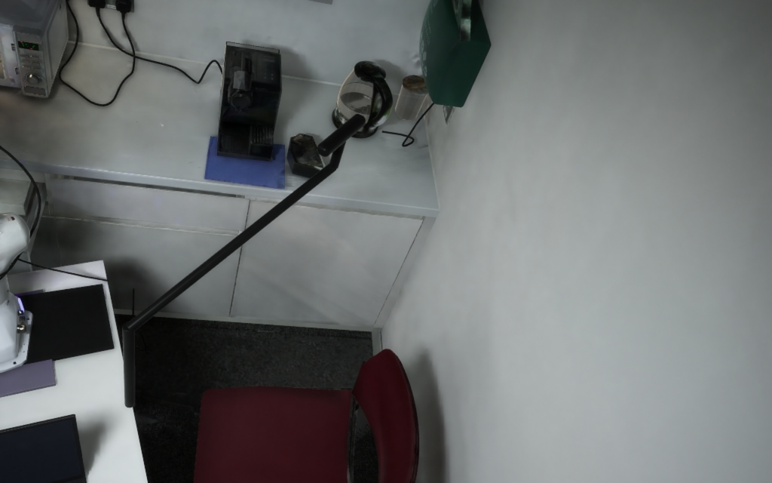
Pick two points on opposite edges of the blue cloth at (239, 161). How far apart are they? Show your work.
Physical size ~ 24.7 cm
Opposite edges: (207, 158), (284, 167)
Size in the image = sqrt((284 - 207)**2 + (167 - 158)**2) = 78 px
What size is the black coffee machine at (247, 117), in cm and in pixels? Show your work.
Physical size ~ 37.3 cm
Opposite edges: (242, 158), (256, 46)
Size in the image = sqrt((256 - 242)**2 + (158 - 46)**2) = 113 px
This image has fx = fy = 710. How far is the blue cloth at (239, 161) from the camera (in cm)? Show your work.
Distance = focal length * physical size / size in the image = 710 * 24.7 / 78 = 224.8 cm
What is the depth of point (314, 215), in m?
2.37
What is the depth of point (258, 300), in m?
2.74
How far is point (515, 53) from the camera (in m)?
1.93
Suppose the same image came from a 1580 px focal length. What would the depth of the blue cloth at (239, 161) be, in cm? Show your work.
Distance = focal length * physical size / size in the image = 1580 * 24.7 / 78 = 500.3 cm
